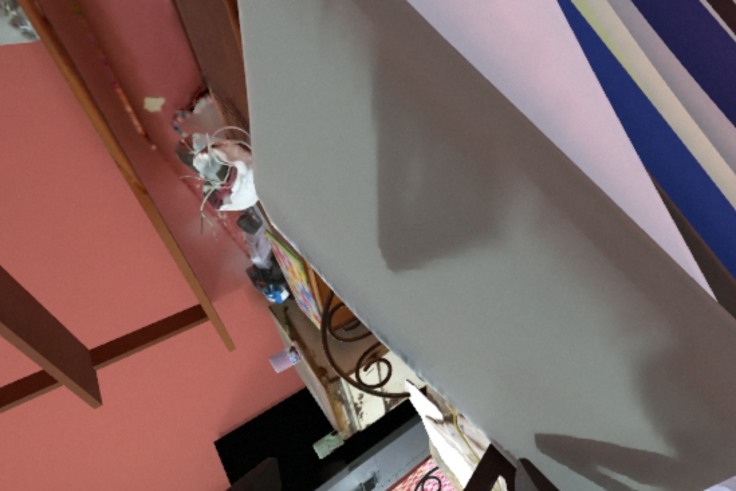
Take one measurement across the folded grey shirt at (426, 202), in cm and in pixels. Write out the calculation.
Actual size ≈ 17.4 cm
Opposite edges: (240, 21), (717, 484)
Size in the image = √((717 - 240)² + (484 - 21)²) = 665 px
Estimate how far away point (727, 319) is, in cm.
6.0
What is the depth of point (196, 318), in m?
1.331
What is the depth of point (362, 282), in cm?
16.2
